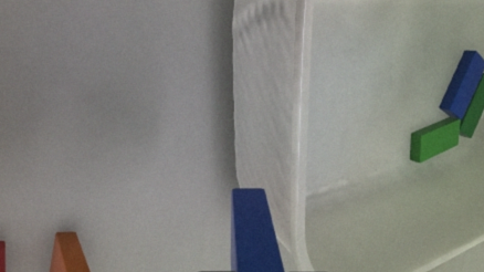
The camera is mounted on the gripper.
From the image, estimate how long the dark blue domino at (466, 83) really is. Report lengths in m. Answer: 0.045 m
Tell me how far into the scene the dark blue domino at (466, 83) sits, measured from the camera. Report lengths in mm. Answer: 248 mm
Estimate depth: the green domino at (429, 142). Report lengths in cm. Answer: 24.2 cm
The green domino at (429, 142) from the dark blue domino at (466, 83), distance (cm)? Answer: 4.8 cm
